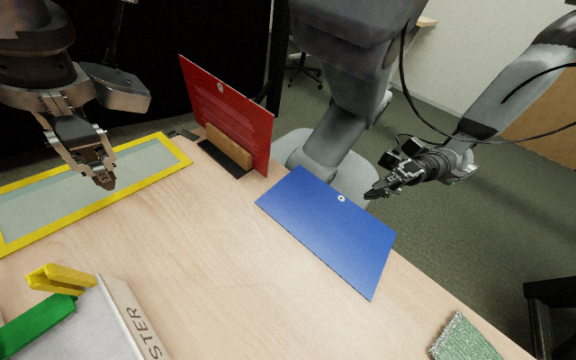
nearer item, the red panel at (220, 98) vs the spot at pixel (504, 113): The red panel at (220, 98)
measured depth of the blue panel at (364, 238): 312 mm
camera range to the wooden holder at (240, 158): 348 mm
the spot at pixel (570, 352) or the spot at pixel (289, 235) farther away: The spot at pixel (570, 352)
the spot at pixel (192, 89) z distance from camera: 352 mm
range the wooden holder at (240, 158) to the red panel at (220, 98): 111 mm
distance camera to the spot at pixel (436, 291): 281 mm
